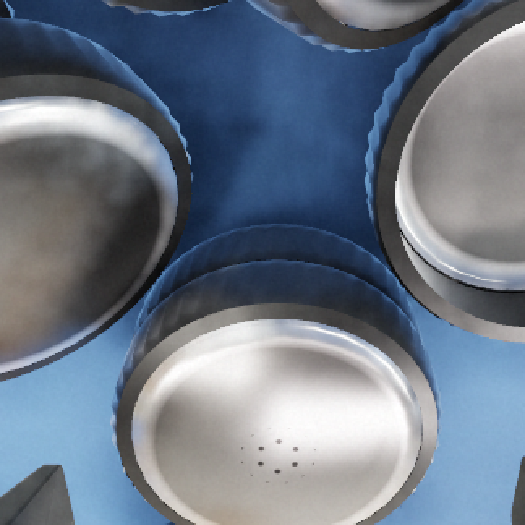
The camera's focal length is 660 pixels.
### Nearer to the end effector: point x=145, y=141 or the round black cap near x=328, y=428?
round black cap near x=328, y=428

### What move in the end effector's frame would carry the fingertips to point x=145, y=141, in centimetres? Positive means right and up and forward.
(-2.0, 5.4, 1.2)

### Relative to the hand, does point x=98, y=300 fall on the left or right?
left

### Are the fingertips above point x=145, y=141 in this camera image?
no

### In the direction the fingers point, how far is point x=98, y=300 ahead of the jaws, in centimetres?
1.4

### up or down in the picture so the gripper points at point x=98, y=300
up

